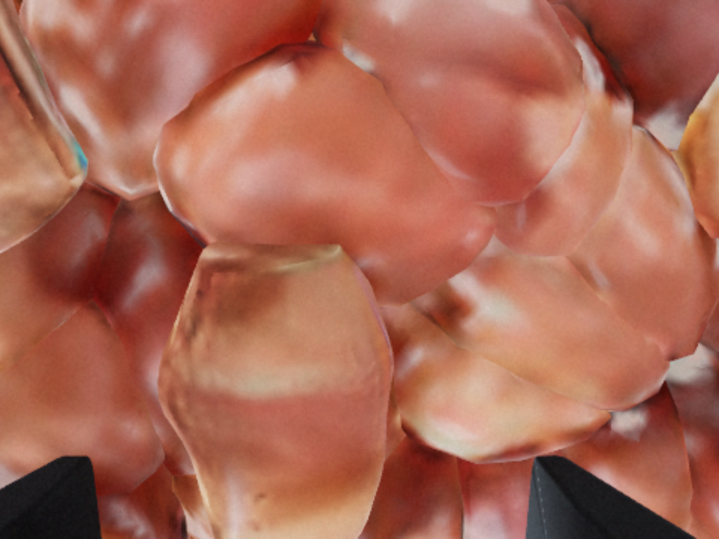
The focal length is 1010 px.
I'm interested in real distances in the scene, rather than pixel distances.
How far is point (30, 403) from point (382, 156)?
4.9 centimetres

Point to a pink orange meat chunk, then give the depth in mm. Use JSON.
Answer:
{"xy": [295, 361], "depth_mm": 96}

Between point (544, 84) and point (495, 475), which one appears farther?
point (495, 475)

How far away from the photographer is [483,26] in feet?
0.30

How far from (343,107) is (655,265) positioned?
0.04m

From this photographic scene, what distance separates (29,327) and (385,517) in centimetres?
4.4

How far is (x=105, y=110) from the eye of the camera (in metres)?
0.10

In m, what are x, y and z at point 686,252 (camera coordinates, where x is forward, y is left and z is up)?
(0.104, -0.033, 0.002)

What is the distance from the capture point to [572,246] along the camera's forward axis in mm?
98

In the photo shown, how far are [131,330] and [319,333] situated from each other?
2.6cm

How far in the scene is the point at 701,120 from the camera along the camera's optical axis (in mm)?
102

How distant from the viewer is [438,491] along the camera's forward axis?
0.11 metres

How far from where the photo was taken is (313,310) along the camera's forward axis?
9.5 centimetres

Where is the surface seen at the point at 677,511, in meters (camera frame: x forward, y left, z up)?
(0.111, -0.035, -0.026)

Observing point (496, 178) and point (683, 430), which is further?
point (683, 430)

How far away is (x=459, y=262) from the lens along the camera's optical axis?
97 millimetres

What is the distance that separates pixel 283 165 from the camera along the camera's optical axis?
92mm
